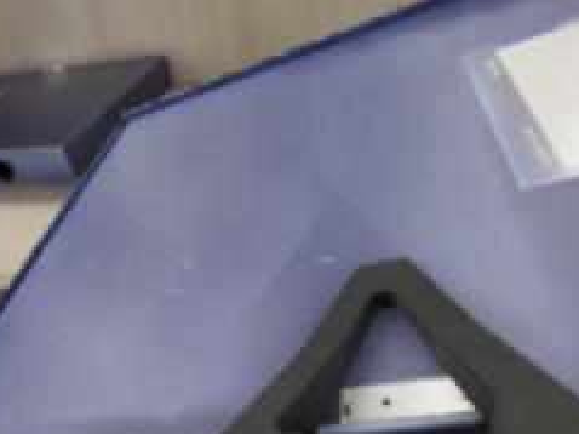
Judging by eye, pixel (289, 408) is 9 cm from the camera.
Of pixel (577, 37) and pixel (301, 250), the shallower in depth is pixel (301, 250).
In this photo, of pixel (241, 195) and pixel (488, 153), the more distant one is pixel (241, 195).
